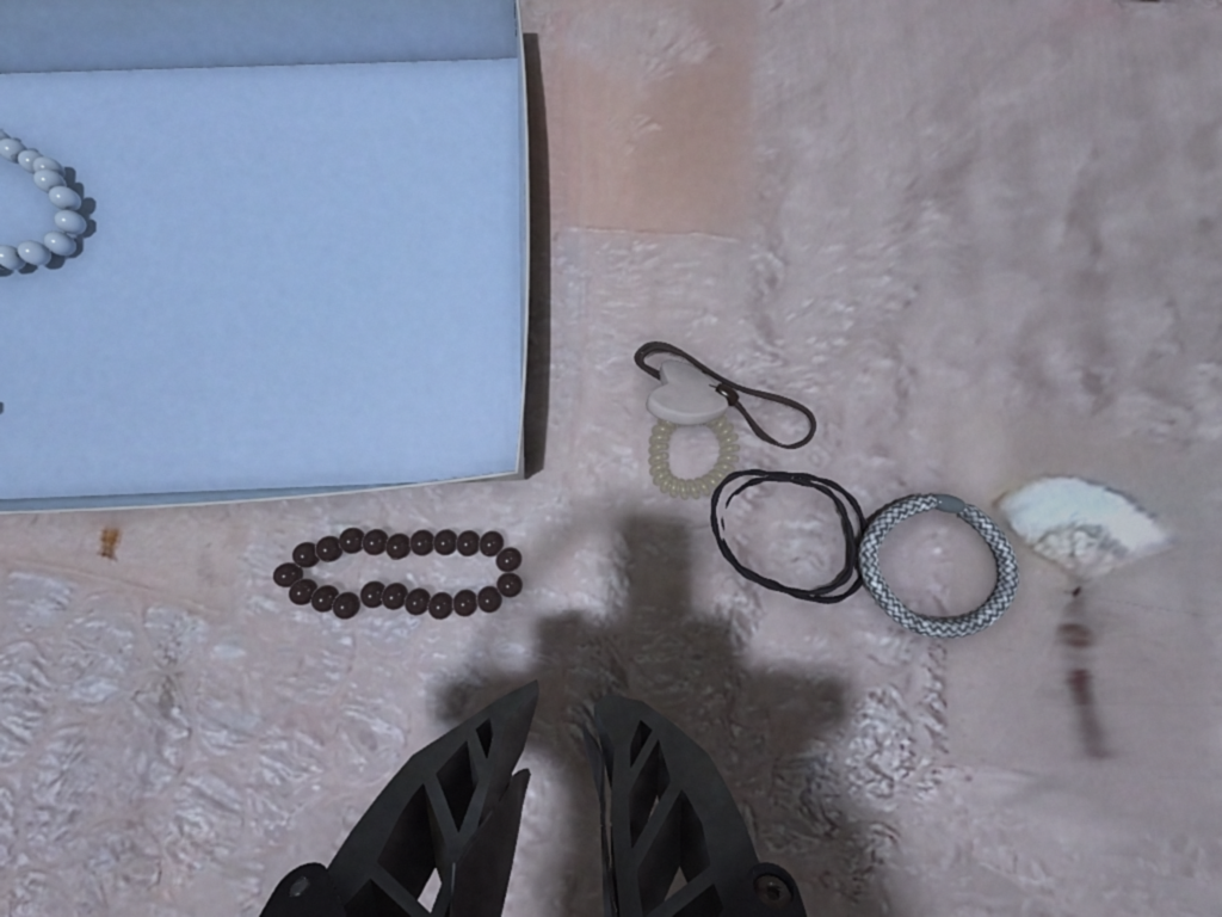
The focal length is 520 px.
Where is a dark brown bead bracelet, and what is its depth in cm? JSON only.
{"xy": [374, 596], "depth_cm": 20.0}
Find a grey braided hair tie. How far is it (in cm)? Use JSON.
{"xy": [997, 540], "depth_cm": 20.8}
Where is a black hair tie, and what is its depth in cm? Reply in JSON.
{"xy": [804, 480], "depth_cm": 21.4}
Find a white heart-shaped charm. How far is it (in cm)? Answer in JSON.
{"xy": [671, 399], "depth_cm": 20.3}
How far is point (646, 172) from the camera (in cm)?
23.6
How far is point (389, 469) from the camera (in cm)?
21.6
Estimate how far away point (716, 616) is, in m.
0.207
